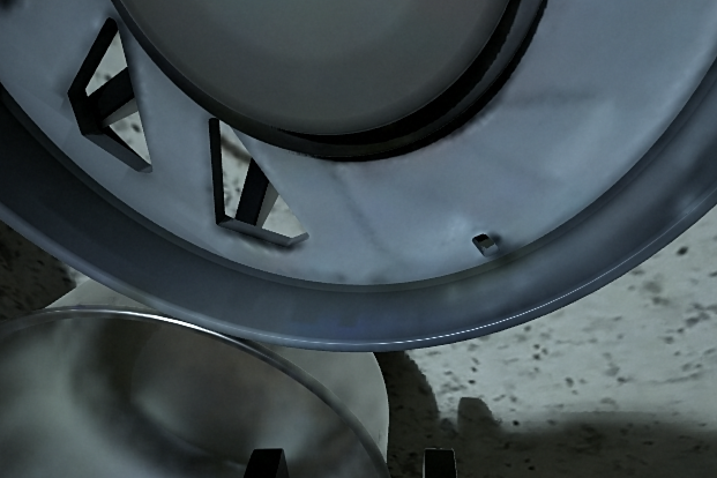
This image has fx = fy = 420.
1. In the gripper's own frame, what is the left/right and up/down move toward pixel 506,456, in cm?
right by 5, down by 4
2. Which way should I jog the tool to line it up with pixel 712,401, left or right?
right
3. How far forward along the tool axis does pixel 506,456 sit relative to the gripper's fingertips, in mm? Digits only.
33
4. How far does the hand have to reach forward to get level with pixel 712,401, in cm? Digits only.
3
